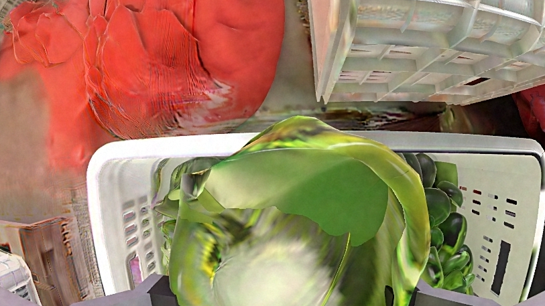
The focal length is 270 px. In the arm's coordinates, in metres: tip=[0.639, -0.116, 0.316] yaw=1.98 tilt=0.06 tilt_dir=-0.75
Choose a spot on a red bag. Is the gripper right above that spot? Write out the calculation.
Red bag: at (141, 60)
Going straight down, the gripper lands at: (289, 196)
Gap right in the picture: about -0.250 m
Gap up in the picture: about 0.207 m
Picture right, in the arm's axes = (cos(yaw), sin(yaw)) = (cos(1.98), sin(1.98)) = (-0.398, 0.917)
Picture up, in the arm's axes = (-sin(yaw), cos(yaw)) = (-0.917, -0.398)
Move = gap right * picture right + gap up * picture up = -0.250 * (-0.398, 0.917) + 0.207 * (-0.917, -0.398) = (-0.090, -0.312) m
New position = tip + move = (0.639, -0.116) + (-0.090, -0.312) = (0.549, -0.428) m
Length of the move = sqrt((-0.090)^2 + (-0.312)^2) = 0.325 m
Lined up (within 0.02 m)? 0.325 >= 0.02, so no
